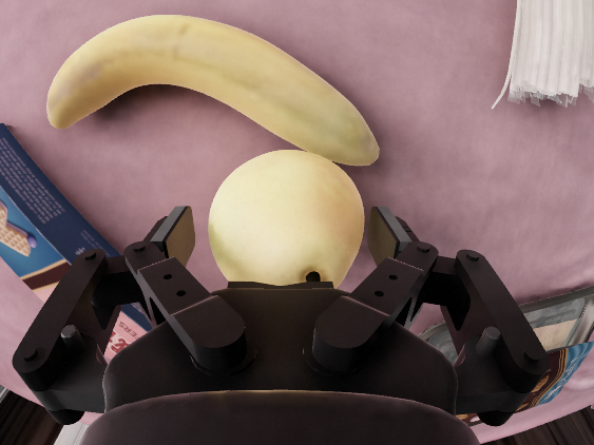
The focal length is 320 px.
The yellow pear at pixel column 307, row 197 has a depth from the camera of 4.8 inches.
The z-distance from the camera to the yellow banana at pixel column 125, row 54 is 4.7 inches.
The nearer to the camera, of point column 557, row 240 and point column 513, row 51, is point column 513, row 51.
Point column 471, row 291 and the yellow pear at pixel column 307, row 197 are 2.7 inches apart.
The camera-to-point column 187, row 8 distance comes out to 5.6 inches.
